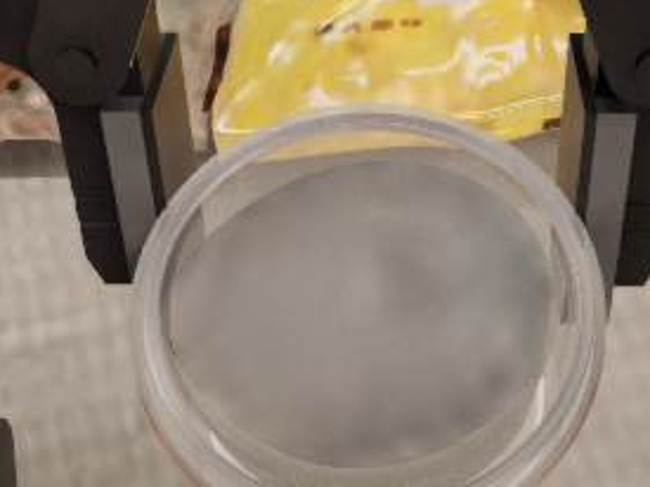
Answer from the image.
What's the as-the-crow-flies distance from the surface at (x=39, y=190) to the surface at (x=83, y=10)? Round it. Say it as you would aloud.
Twenty-seven centimetres.
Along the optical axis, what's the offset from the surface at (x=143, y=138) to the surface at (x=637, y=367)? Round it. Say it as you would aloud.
Twenty-one centimetres.
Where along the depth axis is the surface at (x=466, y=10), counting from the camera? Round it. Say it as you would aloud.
Thirty-nine centimetres.
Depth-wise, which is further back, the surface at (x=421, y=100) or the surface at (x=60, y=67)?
The surface at (x=421, y=100).
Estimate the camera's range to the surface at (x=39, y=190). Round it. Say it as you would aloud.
Forty-two centimetres.
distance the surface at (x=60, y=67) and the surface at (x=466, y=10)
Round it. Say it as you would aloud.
Twenty-five centimetres.
